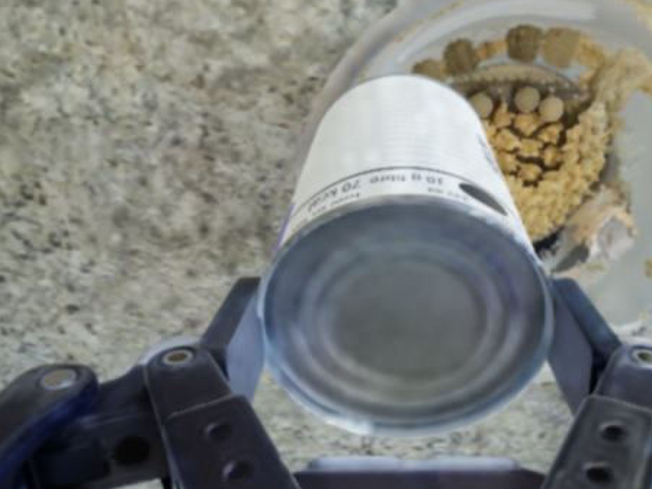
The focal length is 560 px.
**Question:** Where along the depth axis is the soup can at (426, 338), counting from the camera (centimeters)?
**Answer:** 14.5

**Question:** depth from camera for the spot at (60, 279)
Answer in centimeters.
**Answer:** 43.9

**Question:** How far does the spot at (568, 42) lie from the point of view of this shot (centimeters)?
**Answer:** 29.1

